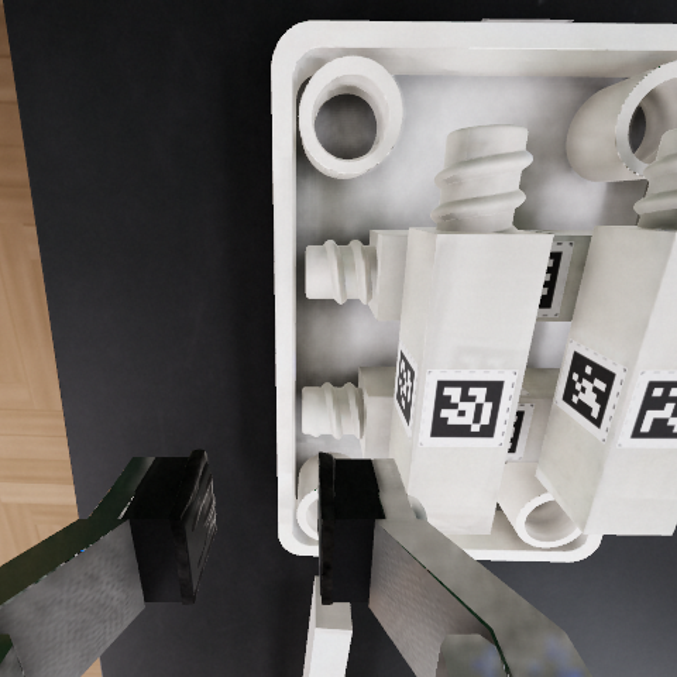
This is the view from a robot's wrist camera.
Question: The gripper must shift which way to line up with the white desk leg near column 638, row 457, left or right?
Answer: right

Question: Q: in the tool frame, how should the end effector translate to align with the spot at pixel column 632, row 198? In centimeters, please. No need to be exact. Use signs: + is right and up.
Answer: [14, 6]

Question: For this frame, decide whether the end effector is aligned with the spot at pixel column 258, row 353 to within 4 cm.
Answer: yes

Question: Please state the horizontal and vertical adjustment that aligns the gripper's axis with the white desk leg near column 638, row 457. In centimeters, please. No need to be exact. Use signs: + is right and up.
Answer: [11, -2]

